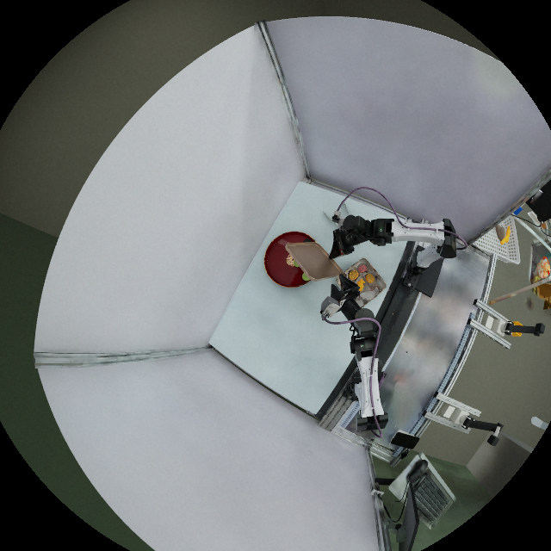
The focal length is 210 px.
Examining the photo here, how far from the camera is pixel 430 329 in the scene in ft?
2.763

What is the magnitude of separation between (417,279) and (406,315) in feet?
0.609

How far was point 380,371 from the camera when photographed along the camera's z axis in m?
0.858

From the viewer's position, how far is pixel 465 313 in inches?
31.29

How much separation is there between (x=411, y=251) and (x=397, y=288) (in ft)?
0.714

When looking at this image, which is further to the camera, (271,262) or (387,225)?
(271,262)

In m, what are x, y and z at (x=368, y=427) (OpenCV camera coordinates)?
(0.283, 0.461, 0.494)

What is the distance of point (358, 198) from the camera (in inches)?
43.84

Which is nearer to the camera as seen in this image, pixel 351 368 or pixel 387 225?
pixel 387 225

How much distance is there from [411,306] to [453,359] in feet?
1.222

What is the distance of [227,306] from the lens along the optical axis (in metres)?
1.166

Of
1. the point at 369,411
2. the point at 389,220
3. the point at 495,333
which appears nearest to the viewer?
the point at 369,411

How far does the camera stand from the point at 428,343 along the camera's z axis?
32.69 inches

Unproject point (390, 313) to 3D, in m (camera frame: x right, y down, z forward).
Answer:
(0.552, 0.184, 0.919)

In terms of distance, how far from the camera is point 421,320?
867mm

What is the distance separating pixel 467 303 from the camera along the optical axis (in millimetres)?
802

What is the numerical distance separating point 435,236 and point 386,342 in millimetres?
574
